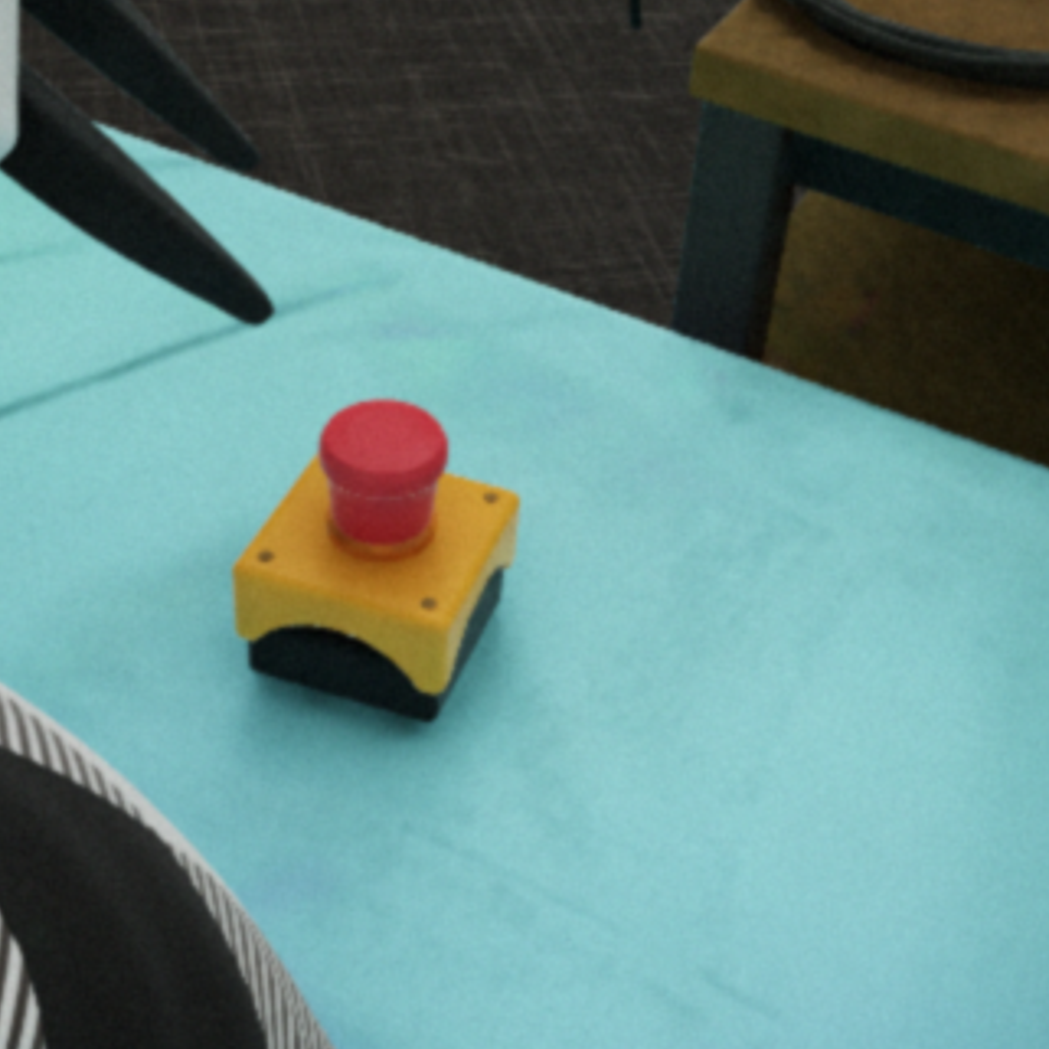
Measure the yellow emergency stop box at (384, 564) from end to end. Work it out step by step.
True size ≈ 8.4 cm
Endpoints: (276, 506), (487, 620)
Size in the image = √((487 − 276)² + (620 − 506)²) = 240 px
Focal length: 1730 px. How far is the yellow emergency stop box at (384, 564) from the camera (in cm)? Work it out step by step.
Distance = focal length × true size / size in the image = 1730 × 8.4 / 240 = 60.5 cm
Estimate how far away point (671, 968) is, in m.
0.535
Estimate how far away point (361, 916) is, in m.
0.534
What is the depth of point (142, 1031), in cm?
26.2
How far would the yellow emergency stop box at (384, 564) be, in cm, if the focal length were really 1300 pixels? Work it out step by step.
Distance = focal length × true size / size in the image = 1300 × 8.4 / 240 = 45.5 cm
